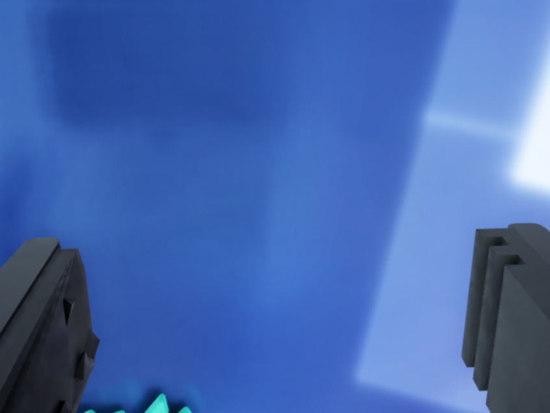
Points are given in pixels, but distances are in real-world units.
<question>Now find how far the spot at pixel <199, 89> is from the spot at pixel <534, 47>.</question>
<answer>5.5 centimeters</answer>
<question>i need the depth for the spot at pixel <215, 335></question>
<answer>12.2 centimeters</answer>
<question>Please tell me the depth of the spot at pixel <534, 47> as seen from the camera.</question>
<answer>10.4 centimeters</answer>
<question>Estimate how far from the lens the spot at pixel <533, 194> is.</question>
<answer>11.4 centimeters</answer>
